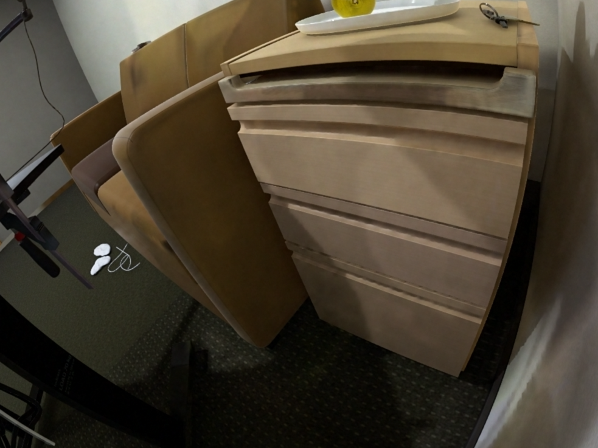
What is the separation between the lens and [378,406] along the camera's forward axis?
2.090ft

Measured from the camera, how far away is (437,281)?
40.5 cm

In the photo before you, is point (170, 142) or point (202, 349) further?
point (202, 349)

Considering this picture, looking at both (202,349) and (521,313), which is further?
(202,349)

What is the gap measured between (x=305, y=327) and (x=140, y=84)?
4.845 feet

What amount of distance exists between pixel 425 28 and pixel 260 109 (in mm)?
230

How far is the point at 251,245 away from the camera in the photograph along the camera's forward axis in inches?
25.81

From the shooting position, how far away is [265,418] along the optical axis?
2.251 feet

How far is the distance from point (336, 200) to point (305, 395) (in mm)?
552

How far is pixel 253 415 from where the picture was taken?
0.70 meters

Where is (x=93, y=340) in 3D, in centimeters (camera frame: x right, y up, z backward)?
(-88.3, -50.1, -106.8)

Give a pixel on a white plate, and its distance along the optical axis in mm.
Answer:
[443, 5], 293 mm

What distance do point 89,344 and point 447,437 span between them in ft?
4.39

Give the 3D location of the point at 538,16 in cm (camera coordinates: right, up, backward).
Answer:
(65.6, 56.9, -53.4)

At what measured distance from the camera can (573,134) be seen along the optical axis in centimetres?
38.7

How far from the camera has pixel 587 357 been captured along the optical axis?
0.507 feet

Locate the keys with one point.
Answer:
(500,21)

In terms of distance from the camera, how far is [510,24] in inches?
9.58

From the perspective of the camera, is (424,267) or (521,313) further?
(521,313)
